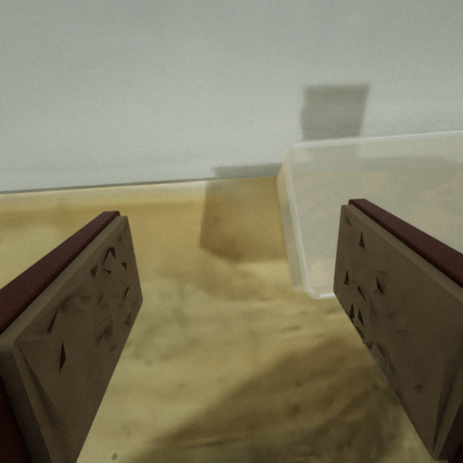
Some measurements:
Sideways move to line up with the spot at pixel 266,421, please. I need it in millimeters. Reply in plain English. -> 19 millimetres to the right to line up with the spot at pixel 266,421.
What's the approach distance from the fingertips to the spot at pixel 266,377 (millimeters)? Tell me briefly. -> The spot at pixel 266,377: 63 millimetres.
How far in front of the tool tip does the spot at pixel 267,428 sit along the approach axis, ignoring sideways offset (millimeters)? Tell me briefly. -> 48 millimetres more.
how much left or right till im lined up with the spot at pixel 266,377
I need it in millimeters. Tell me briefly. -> 20 millimetres to the right, approximately.
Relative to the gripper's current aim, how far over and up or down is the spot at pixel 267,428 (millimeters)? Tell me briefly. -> About 19 millimetres to the right and 129 millimetres down.
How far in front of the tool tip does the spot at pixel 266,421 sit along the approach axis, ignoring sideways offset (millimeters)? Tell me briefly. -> About 50 millimetres.
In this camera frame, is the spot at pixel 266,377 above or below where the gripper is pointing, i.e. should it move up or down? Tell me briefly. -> Down, in its own frame.
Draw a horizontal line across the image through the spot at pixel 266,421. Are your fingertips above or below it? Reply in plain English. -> The fingertips appear above the spot at pixel 266,421 in the image.
